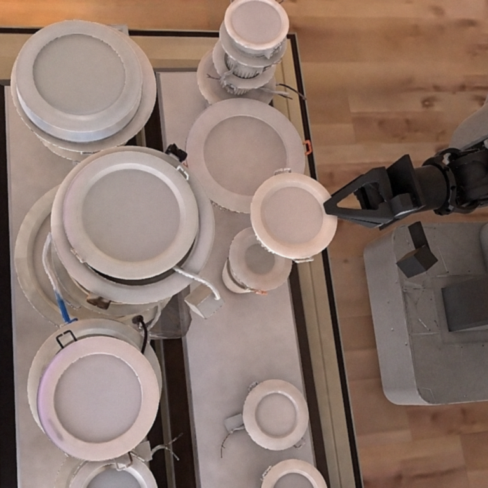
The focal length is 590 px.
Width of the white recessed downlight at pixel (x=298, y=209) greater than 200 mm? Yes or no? No.
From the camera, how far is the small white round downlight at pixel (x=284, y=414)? That's 818 mm.
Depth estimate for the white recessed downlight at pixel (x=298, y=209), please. Roughly 713 mm.
